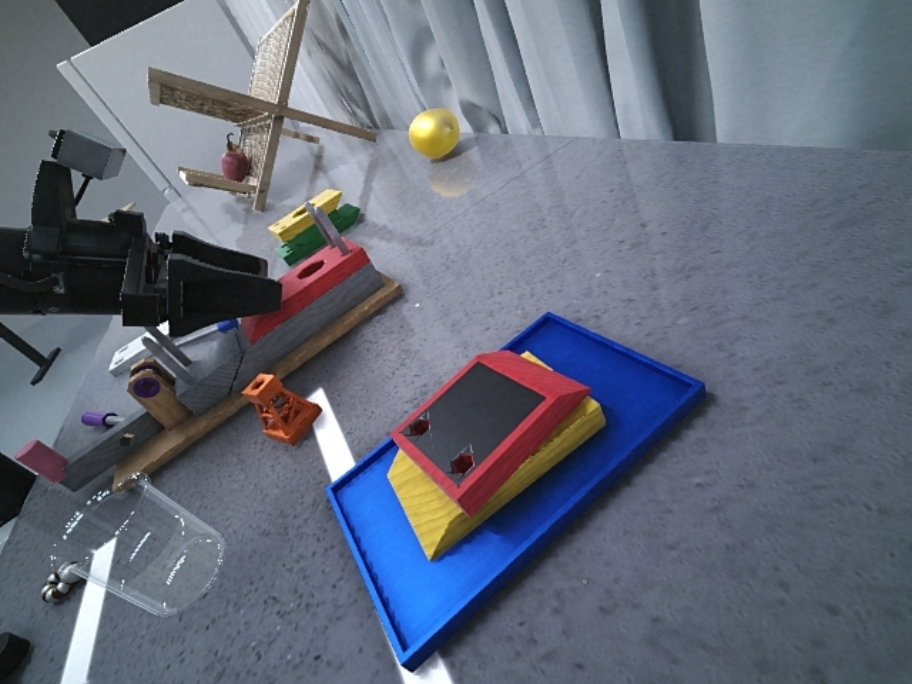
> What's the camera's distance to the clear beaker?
About 0.22 meters
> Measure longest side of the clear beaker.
About 0.07 meters
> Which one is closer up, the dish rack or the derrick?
The derrick
